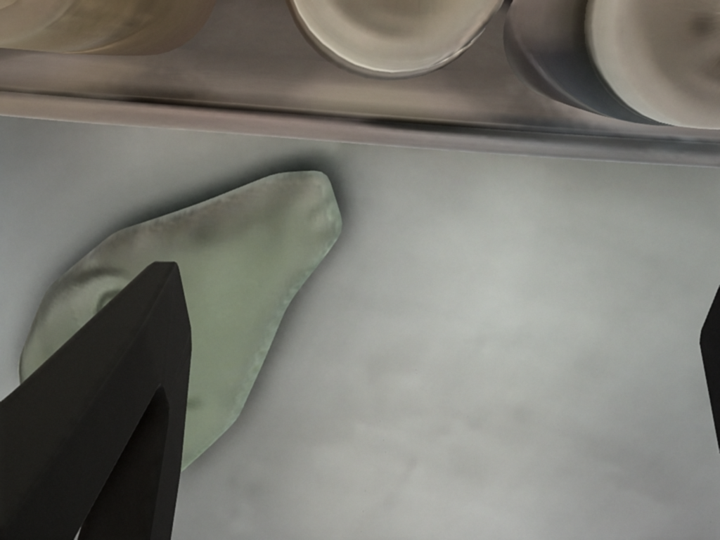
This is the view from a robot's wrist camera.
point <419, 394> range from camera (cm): 37.5
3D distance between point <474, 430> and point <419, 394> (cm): 3.0
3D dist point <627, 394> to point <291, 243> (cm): 16.4
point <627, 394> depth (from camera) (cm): 37.3
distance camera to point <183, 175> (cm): 35.3
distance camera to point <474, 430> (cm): 37.8
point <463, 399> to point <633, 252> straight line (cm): 9.7
